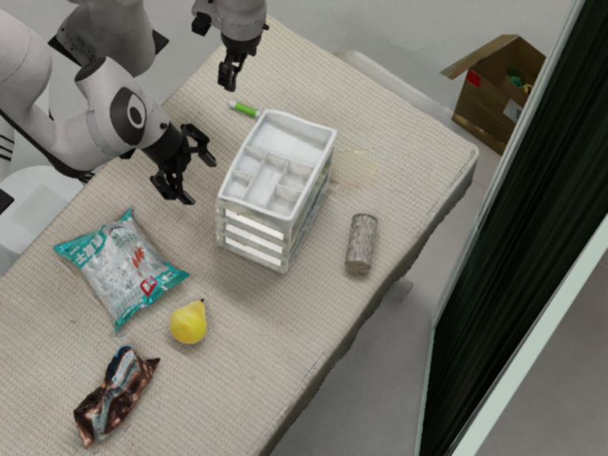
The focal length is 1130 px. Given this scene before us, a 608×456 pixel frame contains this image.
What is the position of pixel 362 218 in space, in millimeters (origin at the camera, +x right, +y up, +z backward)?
(119, 18, -2280)

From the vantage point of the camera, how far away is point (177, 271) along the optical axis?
7.306 feet

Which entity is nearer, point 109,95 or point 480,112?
point 109,95

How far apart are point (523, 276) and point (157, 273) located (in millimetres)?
755

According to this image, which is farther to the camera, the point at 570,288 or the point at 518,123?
the point at 518,123

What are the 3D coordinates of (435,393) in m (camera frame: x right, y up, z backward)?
(0.319, -0.402, -2.748)

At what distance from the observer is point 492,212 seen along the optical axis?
7.649 feet

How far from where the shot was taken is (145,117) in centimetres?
195.8

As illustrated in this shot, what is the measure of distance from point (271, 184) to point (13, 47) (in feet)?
2.01

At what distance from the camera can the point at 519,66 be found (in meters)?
3.22

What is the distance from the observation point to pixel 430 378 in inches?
114.54

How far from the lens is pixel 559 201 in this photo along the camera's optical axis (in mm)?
1655

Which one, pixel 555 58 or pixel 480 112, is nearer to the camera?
pixel 555 58

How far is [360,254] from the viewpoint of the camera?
2.25 m

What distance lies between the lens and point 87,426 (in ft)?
6.78

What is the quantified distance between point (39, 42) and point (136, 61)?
67.6 cm

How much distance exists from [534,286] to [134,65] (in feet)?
3.62
